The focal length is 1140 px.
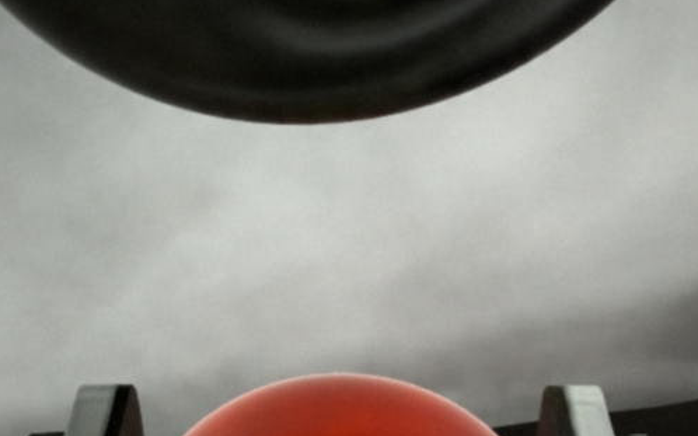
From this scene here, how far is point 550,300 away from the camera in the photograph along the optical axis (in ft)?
0.805

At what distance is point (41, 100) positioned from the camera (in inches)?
8.79

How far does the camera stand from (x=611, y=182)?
0.236 metres

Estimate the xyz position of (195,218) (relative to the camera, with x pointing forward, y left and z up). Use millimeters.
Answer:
(234, 31, 0)

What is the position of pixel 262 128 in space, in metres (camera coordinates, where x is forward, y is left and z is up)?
(0.228, 0.017, 0.018)

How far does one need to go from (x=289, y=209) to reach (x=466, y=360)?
0.172 feet

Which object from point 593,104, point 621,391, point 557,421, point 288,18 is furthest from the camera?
point 621,391

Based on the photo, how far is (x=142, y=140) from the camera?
8.95 inches

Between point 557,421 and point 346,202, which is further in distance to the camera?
point 346,202

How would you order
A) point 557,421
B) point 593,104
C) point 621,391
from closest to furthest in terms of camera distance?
point 557,421, point 593,104, point 621,391

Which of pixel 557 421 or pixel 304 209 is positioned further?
pixel 304 209

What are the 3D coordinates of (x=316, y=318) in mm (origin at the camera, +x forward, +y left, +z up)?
(244, 7, -22)

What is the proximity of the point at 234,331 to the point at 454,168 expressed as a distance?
58 mm

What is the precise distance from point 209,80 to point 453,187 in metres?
0.141

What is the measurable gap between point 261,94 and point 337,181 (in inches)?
5.34

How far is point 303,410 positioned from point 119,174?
10.4 centimetres

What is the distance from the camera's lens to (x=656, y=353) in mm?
251

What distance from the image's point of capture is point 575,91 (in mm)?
229

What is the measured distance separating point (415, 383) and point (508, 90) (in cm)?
6.8

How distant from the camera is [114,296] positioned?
0.239 metres

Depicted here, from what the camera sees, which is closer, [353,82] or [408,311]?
[353,82]

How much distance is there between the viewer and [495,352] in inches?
9.80

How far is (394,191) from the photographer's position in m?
0.234
